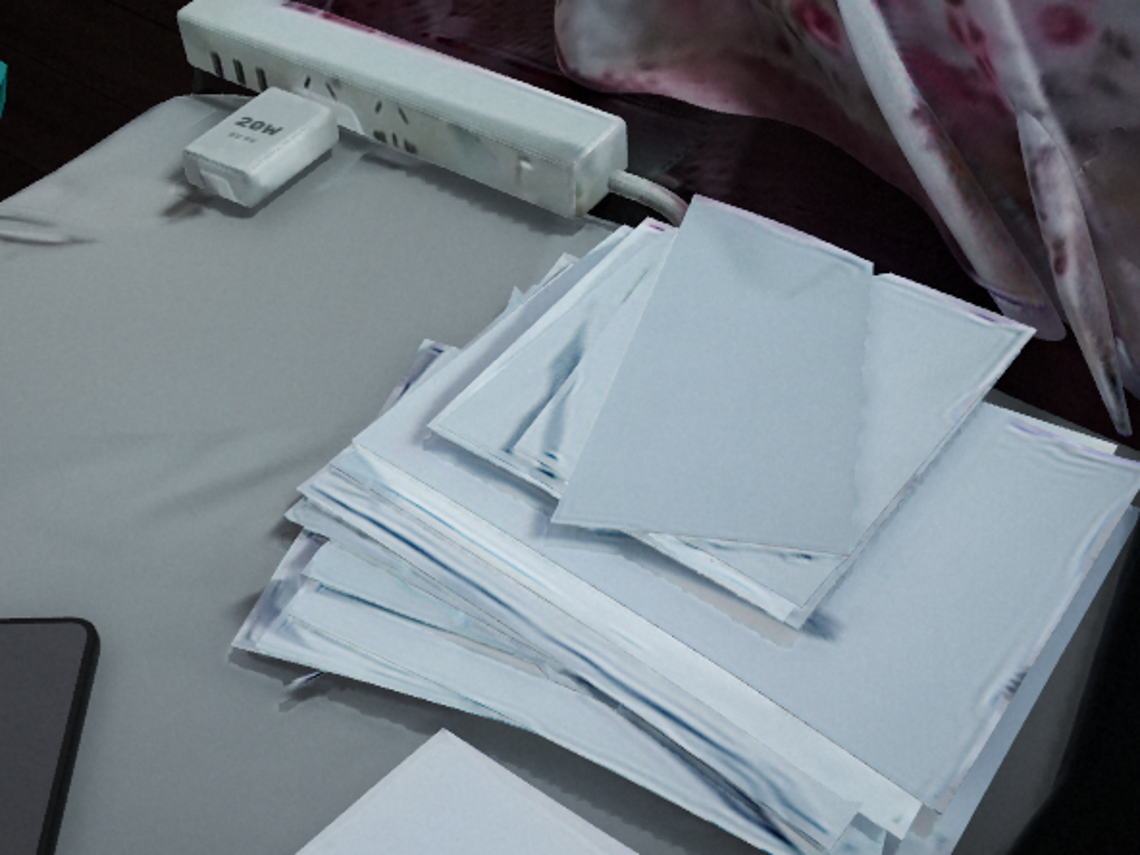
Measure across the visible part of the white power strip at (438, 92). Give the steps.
Real span: about 4.4 cm
Endpoints: (416, 155), (452, 56)
Span in the image = sqrt((452 - 416)^2 + (155 - 56)^2) = 105 px
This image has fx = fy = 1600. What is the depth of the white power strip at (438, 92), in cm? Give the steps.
Depth = focal length * real span / span in the image = 1600 * 4.4 / 105 = 67.0 cm
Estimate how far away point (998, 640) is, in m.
0.45
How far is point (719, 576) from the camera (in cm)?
46.5
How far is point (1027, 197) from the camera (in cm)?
55.2
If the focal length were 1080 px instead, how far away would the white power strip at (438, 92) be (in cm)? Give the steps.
Depth = focal length * real span / span in the image = 1080 * 4.4 / 105 = 45.3 cm
